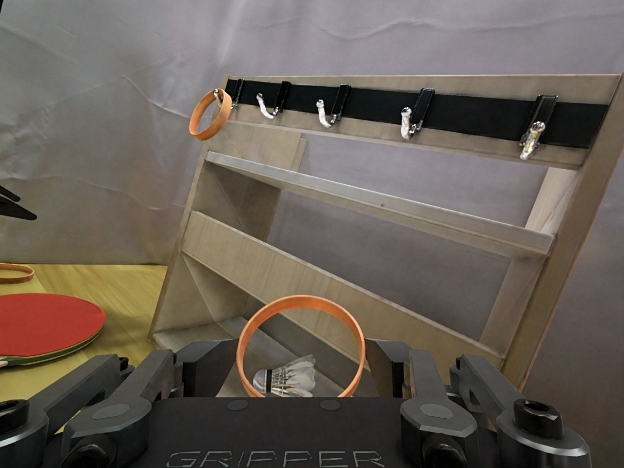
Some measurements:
In the left-right direction, the wooden rack at [233, 252] is displaced from the claw by 89 mm to the left.
Measured at the fingertips, my distance to the red table tennis paddle at [24, 344] is 353 mm.
In the plane perpendicular to the gripper's axis, the tool must move to align with the white shuttlecock at [300, 372] by 8 mm to the left and 86 mm down.
The estimated depth of the white shuttlecock at [300, 372] from the camera is 331 mm.
The remaining forward travel before the fingers are even with the wooden rack at [233, 252] is 162 mm.
